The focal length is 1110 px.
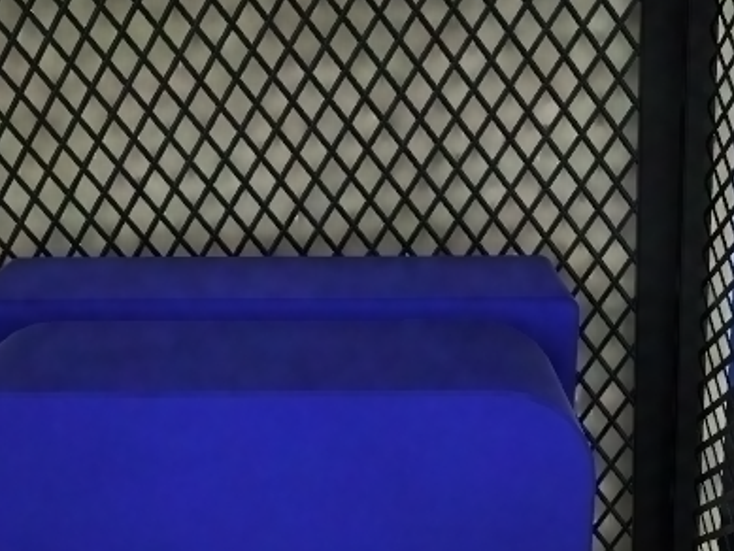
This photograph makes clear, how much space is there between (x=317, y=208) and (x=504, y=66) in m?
0.027

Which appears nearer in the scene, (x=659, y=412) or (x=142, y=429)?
(x=142, y=429)

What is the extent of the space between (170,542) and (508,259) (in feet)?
0.172

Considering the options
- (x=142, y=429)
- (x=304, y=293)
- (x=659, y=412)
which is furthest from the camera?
(x=659, y=412)

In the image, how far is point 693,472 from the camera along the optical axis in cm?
13.6

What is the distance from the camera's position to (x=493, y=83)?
0.127 meters

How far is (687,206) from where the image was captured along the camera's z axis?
0.416 feet

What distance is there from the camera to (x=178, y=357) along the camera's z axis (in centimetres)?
10.1

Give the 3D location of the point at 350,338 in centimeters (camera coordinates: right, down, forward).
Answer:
(-0.2, 0.6, 10.6)

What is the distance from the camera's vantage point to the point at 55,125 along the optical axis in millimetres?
129

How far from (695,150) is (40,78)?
0.075m

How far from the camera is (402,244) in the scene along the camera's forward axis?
0.429 ft

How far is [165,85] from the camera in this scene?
0.412 feet

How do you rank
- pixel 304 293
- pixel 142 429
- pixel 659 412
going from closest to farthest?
pixel 142 429
pixel 304 293
pixel 659 412

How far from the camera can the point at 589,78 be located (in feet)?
0.417

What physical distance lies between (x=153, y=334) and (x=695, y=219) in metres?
0.063

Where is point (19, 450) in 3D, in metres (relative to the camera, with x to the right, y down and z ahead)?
(-0.030, 0.015, 0.094)

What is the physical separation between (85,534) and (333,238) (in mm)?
50

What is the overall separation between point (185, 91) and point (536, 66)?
0.131 feet

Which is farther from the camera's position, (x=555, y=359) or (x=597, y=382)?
(x=597, y=382)

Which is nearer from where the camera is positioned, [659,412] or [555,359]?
[555,359]

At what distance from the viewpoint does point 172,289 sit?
11.6 cm

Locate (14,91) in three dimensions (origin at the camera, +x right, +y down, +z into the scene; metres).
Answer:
(-0.040, -0.021, 0.126)
